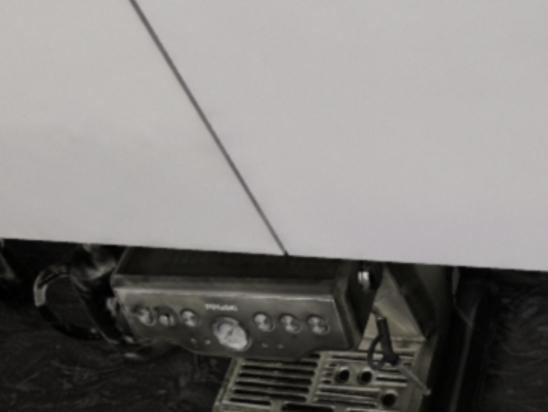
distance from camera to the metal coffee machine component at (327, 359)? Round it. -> Close to 42 in.
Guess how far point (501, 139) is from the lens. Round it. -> Approximately 19 in.
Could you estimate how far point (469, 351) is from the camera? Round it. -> The depth is 41 in.
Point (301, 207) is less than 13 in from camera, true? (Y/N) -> N
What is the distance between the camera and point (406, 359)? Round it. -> About 40 in.
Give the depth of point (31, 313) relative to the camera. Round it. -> Depth: 59 in.
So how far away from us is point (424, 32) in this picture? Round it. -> 17 in or so.
